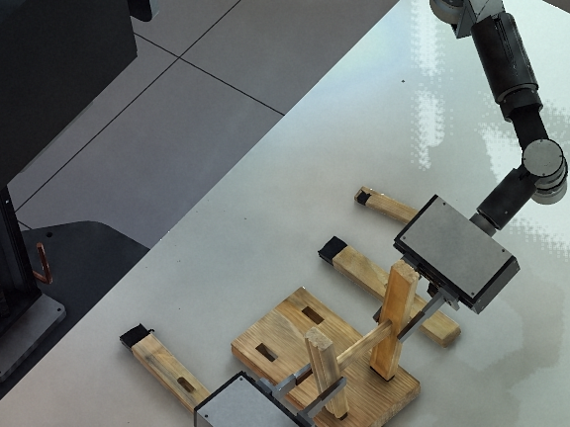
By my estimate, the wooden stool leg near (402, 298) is 2.68 m from the camera.
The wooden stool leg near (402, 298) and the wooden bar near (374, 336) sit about 0.07 m from each other.
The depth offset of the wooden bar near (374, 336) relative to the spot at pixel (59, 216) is -1.32 m.
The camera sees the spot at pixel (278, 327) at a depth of 2.88 m.
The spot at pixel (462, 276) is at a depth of 2.72 m.
